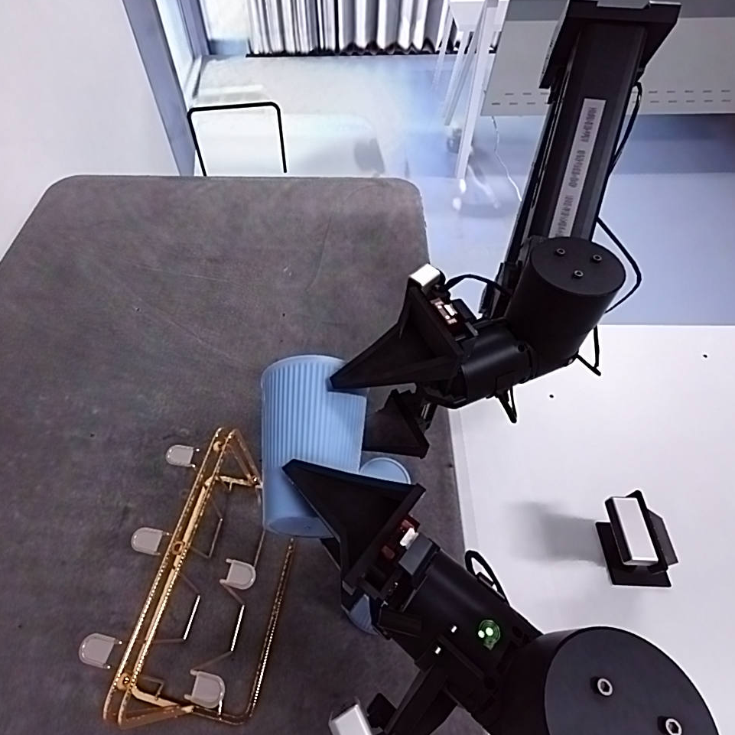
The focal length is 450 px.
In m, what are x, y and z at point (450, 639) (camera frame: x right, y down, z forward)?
(0.041, 0.139, 0.242)

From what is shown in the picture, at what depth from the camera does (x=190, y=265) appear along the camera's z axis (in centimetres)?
76.8

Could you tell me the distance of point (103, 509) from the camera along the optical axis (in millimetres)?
536

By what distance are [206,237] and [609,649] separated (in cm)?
81.7

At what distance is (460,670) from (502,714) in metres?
0.024

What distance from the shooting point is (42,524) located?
52.2cm

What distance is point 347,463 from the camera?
294 millimetres

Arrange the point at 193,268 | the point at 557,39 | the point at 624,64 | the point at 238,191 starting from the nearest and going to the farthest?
the point at 624,64 < the point at 557,39 < the point at 193,268 < the point at 238,191

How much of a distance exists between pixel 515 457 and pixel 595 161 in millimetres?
357

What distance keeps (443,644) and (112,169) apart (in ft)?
4.571

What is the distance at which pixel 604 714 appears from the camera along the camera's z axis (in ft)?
0.589

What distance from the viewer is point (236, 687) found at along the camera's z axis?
1.493ft

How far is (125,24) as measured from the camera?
4.054ft

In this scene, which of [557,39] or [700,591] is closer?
[557,39]

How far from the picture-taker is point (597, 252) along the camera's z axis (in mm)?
327

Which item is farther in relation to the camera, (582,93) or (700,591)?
(700,591)

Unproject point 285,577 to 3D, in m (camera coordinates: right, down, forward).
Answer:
(-0.095, 0.235, 0.509)

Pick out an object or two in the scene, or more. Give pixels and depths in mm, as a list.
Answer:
- gold wire cup holder (207, 695): 335 mm
